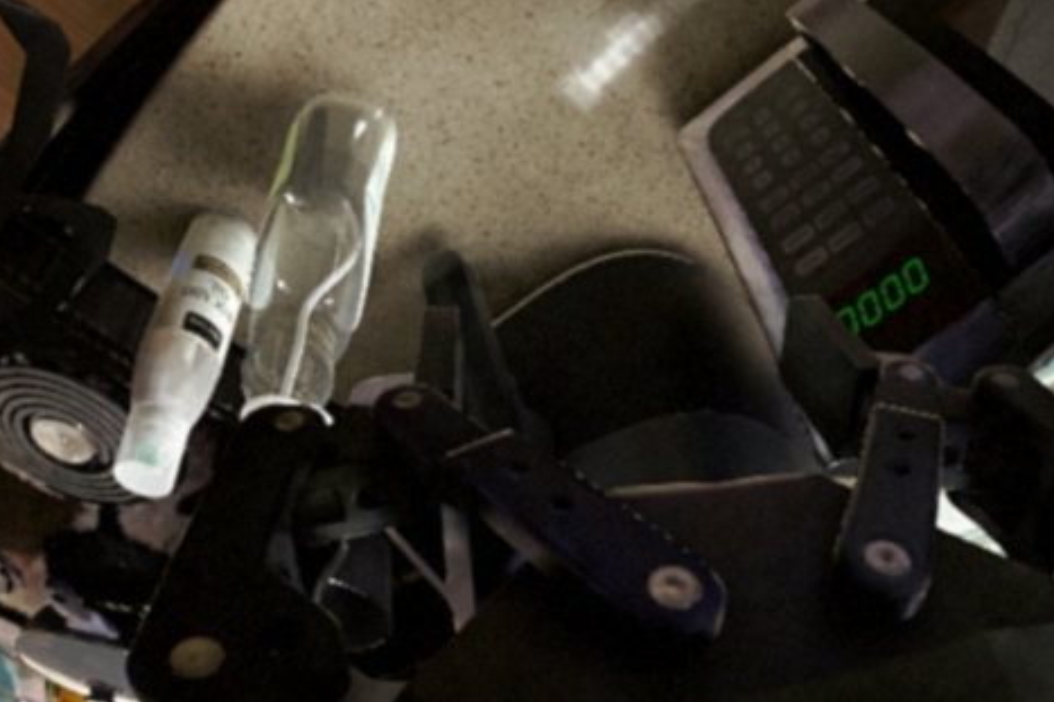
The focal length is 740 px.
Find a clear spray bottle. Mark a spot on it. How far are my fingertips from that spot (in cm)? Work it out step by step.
Where the fingertips would meet: pixel (621, 326), depth ≈ 17.1 cm
Clear spray bottle: pixel (321, 154), depth ≈ 36.6 cm
Forward = object depth - fingertip depth = 36.6 - 17.1 = 19.5 cm
Right of the fingertips ≈ -12.9 cm
Down from the fingertips ≈ -6.7 cm
Distance = √(forward² + right² + down²) = √(19.5² + (-12.9)² + (-6.7)²) = 24.3 cm
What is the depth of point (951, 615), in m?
0.068
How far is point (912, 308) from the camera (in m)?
0.260
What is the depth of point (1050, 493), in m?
0.095
